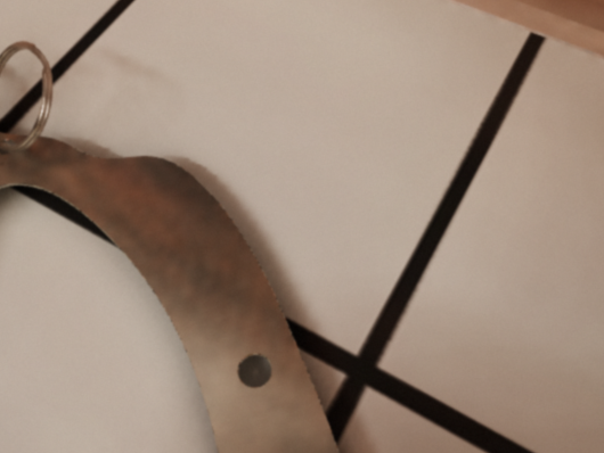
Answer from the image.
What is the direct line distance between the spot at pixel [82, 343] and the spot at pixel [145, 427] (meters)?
roughly 0.021 m
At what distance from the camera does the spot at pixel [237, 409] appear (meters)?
roughly 0.100 m
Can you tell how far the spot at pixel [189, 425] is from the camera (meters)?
roughly 0.105 m
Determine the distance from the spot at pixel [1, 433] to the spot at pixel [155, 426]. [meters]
roughly 0.028 m
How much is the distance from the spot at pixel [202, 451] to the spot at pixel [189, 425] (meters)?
roughly 0.005 m
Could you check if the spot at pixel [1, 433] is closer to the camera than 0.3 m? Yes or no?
yes
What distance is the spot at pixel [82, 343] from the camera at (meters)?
roughly 0.112 m
